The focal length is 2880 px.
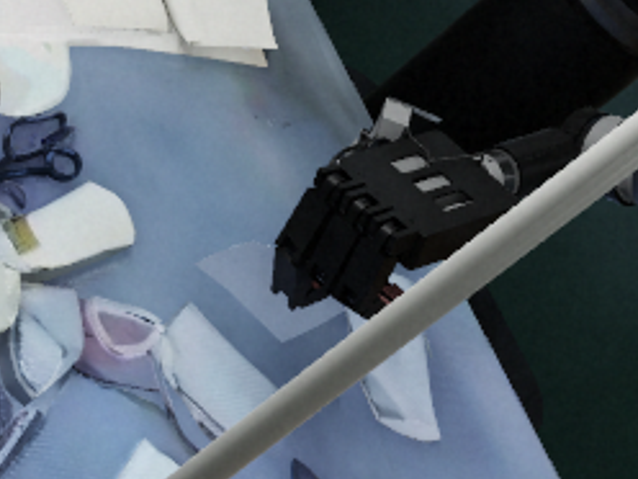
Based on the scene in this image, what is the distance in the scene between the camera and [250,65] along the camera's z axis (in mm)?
2795

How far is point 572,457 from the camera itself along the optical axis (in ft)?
13.58

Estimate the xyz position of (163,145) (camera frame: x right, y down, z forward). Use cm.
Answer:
(-14.3, -8.6, 264.7)

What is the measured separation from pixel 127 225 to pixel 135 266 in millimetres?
37

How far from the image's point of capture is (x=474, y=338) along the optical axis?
9.170 ft

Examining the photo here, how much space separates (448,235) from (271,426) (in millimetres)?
426

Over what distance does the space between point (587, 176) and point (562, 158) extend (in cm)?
72.4

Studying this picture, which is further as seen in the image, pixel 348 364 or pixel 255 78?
pixel 255 78

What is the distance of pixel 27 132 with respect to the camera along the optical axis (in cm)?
253.7

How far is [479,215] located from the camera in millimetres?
2383

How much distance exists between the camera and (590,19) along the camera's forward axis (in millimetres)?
2899

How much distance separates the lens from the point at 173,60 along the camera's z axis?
2.72 m

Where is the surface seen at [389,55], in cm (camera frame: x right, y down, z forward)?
(10.7, -27.9, 437.2)

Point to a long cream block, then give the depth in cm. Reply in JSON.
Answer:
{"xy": [68, 238], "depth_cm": 246.6}

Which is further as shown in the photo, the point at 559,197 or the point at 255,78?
the point at 255,78

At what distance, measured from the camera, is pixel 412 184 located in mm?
2384

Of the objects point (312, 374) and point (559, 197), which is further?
point (312, 374)

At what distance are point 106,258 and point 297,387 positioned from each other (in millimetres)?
592
